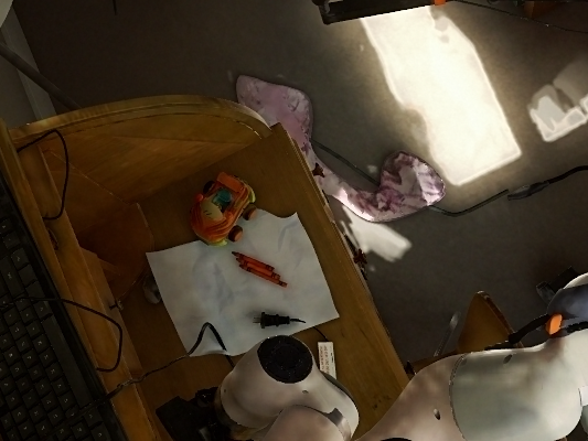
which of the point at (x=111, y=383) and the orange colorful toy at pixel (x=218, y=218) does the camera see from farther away the orange colorful toy at pixel (x=218, y=218)
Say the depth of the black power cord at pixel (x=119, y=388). around 99 cm
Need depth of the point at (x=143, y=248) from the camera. around 147 cm
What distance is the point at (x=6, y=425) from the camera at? around 99 cm
